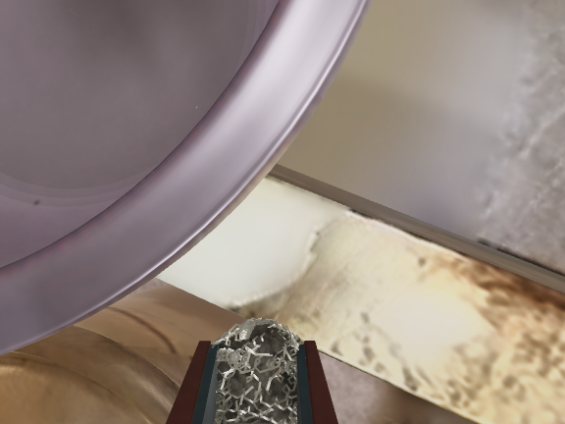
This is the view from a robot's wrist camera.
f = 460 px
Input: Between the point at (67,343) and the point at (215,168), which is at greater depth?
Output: The point at (67,343)
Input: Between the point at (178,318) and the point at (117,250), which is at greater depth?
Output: The point at (178,318)
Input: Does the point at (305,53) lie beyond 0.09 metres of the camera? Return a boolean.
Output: True
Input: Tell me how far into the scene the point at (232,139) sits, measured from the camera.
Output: 0.138 metres
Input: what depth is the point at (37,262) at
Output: 0.144 metres
